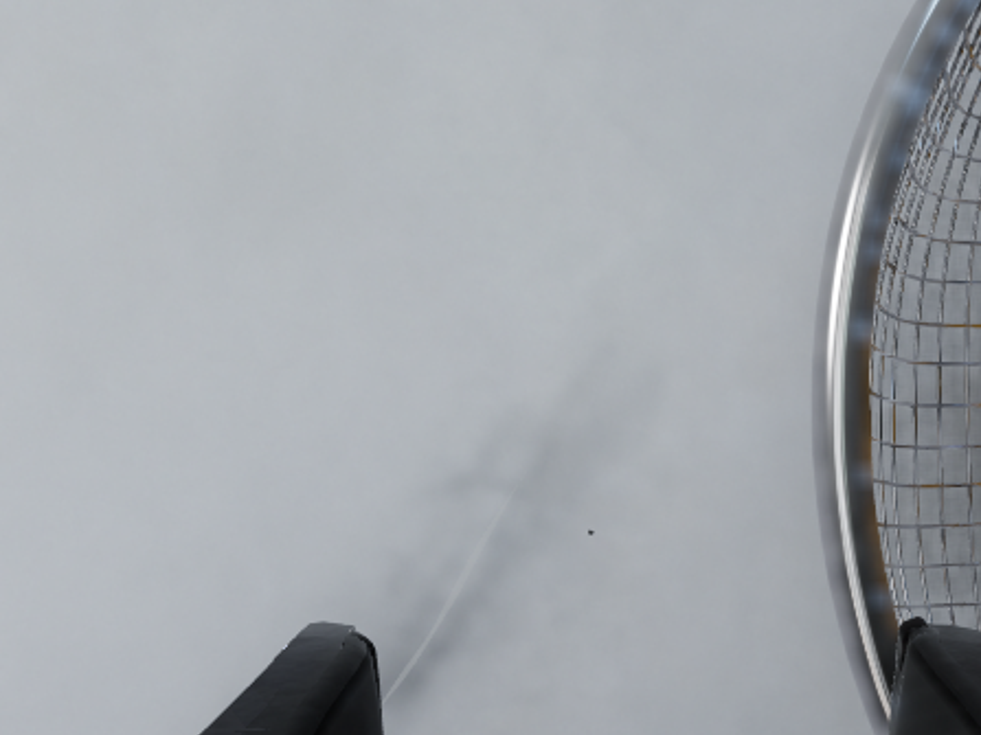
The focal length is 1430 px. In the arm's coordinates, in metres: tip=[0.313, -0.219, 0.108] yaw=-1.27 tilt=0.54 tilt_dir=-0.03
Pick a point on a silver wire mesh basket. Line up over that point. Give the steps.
Silver wire mesh basket: pixel (894, 139)
Spot straight below the gripper: (492, 651)
Gap right in the picture ≈ 0.039 m
Gap up in the picture ≈ 0.063 m
Picture right, in the arm's axes = (cos(yaw), sin(yaw)) = (cos(-1.27), sin(-1.27)) = (0.296, -0.955)
Picture up, in the arm's axes = (-sin(yaw), cos(yaw)) = (0.955, 0.296)
Move = gap right × picture right + gap up × picture up = 0.039 × (0.296, -0.955) + 0.063 × (0.955, 0.296) = (0.072, -0.019) m
Target = tip + move = (0.313, -0.219) + (0.072, -0.019) = (0.385, -0.238) m
Distance to move = √(0.072² + (-0.019)²) = 0.074 m
Lined up before moving (within 0.02 m)? 0.074 ≥ 0.02, so no
